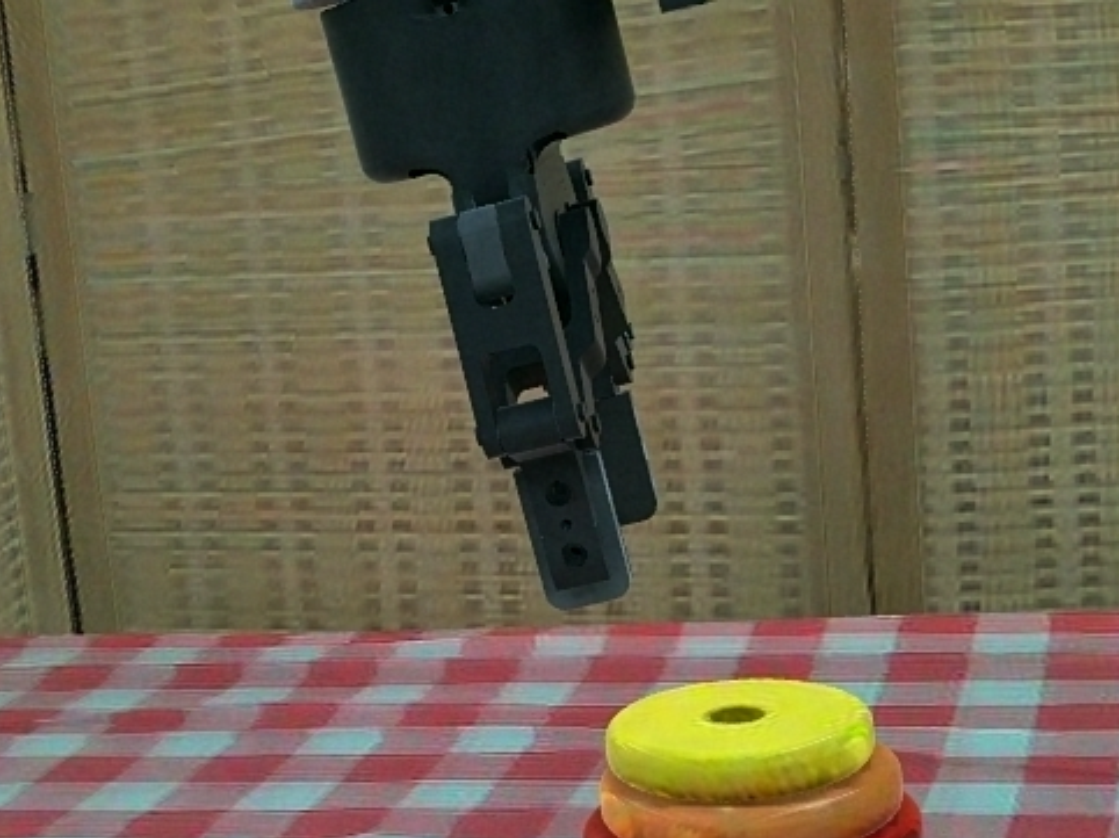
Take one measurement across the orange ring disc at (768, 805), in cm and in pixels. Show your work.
Real span ≈ 8.5 cm
Endpoints: (603, 821), (903, 793)
Span in pixels = √((903 − 603)² + (821 − 793)²) = 301 px
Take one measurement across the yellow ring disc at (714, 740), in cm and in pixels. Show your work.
Real span ≈ 7.6 cm
Endpoints: (605, 740), (874, 740)
Span in pixels = 874 − 605 = 269 px
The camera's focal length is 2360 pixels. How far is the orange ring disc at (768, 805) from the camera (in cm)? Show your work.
Depth = focal length × real span ÷ span in pixels = 2360 × 8.5 ÷ 301 = 66.6 cm
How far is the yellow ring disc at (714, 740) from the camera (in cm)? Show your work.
Depth = focal length × real span ÷ span in pixels = 2360 × 7.6 ÷ 269 = 66.7 cm
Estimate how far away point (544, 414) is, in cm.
56.5
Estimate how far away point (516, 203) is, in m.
0.562
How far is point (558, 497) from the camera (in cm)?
58.9
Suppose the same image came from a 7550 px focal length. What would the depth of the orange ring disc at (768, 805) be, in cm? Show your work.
Depth = focal length × real span ÷ span in pixels = 7550 × 8.5 ÷ 301 = 213.2 cm
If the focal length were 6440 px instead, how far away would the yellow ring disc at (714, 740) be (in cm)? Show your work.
Depth = focal length × real span ÷ span in pixels = 6440 × 7.6 ÷ 269 = 181.9 cm
